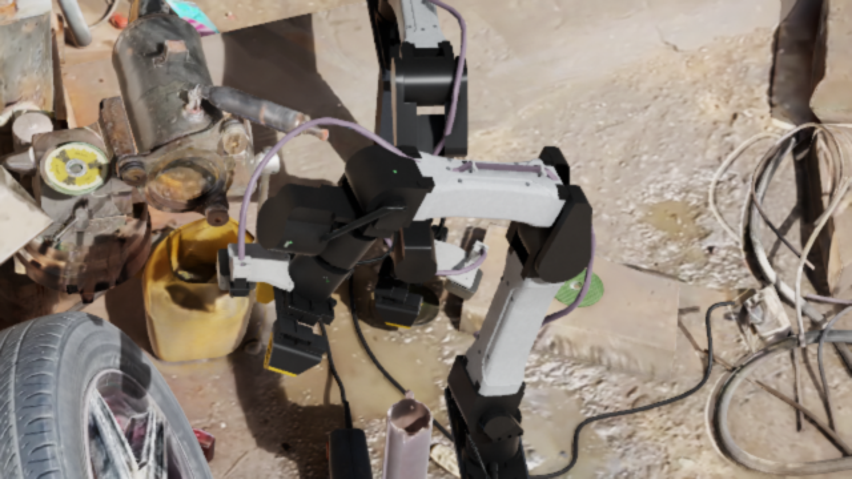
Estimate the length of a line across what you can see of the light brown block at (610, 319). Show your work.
Actual span ≈ 14.8 cm
Edge pixels: (600, 364), (623, 265)
Apparent span = sqrt((623 - 600)^2 + (364 - 265)^2) = 102 px
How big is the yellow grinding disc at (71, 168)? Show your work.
Actual span ≈ 8.5 cm
Edge pixels: (39, 168), (111, 168)
Apparent span = 111 - 39 = 72 px
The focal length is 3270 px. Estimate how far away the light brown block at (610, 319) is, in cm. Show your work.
Depth = focal length * actual span / apparent span = 3270 * 14.8 / 102 = 474.5 cm
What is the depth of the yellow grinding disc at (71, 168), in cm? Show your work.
Depth = focal length * actual span / apparent span = 3270 * 8.5 / 72 = 386.0 cm
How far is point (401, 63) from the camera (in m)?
4.058
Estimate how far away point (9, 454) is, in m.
3.659
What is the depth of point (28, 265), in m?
3.985
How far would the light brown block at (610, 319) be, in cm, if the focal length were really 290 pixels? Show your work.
Depth = focal length * actual span / apparent span = 290 * 14.8 / 102 = 42.1 cm
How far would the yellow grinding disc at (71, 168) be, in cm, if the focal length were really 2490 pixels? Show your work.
Depth = focal length * actual span / apparent span = 2490 * 8.5 / 72 = 294.0 cm
